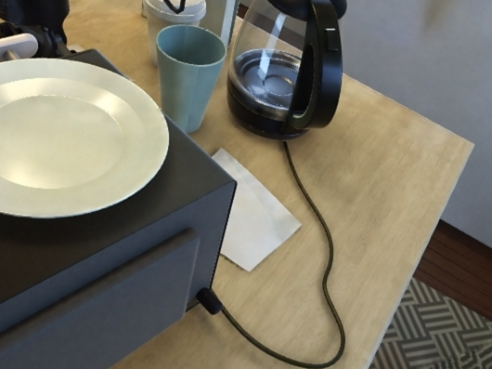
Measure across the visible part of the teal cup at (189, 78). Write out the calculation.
Actual size ~ 7.7 cm
Edge pixels: (158, 67), (214, 87)
Size in the image = sqrt((214 - 158)**2 + (87 - 67)**2) = 59 px
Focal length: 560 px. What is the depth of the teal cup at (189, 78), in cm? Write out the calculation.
Depth = focal length * actual size / size in the image = 560 * 7.7 / 59 = 73.1 cm
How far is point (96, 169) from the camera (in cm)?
42.1
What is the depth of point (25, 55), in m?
0.516
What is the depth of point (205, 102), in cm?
75.5
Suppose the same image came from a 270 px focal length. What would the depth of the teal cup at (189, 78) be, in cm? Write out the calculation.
Depth = focal length * actual size / size in the image = 270 * 7.7 / 59 = 35.2 cm
